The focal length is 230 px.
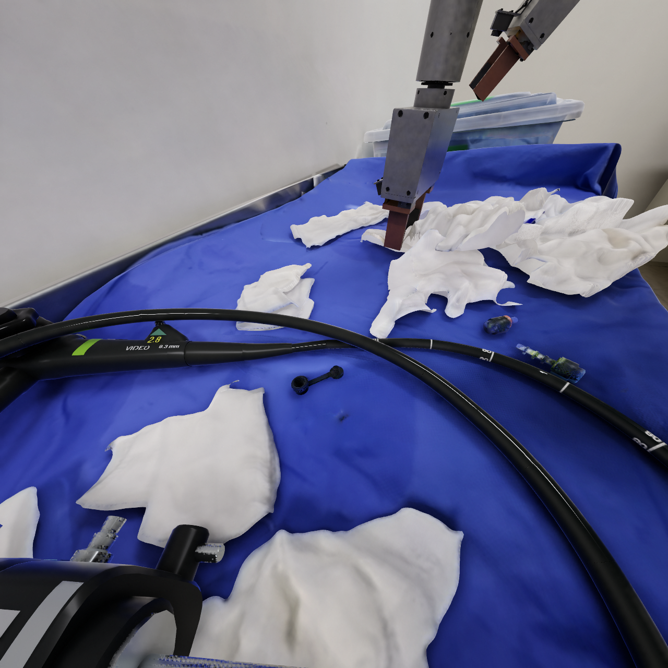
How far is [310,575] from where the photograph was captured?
11.1 cm

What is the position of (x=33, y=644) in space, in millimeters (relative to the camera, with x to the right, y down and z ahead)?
(-78, 80, 60)

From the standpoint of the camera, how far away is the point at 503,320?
0.737 feet

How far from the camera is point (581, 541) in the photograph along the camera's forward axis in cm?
11.3

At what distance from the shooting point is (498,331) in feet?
0.738

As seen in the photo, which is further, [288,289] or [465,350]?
[288,289]

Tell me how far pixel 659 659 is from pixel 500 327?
19.1 centimetres

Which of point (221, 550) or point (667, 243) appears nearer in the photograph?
point (221, 550)

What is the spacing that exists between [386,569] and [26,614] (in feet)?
0.433

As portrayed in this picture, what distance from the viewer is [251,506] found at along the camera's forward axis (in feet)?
0.446

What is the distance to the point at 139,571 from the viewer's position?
0.084 m

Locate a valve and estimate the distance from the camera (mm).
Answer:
[564,370], 179 mm

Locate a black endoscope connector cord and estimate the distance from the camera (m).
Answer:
(622, 600), 0.098 m

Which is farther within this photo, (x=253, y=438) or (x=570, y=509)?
(x=253, y=438)

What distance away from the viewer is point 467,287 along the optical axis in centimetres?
25.6

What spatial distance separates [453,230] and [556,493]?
0.265 metres

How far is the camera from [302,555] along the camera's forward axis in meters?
0.126

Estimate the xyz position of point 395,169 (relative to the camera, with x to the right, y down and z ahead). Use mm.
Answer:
(72, -192, 270)

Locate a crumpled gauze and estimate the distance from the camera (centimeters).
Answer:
(589, 238), 26.8 centimeters

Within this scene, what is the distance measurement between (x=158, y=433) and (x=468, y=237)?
0.342m
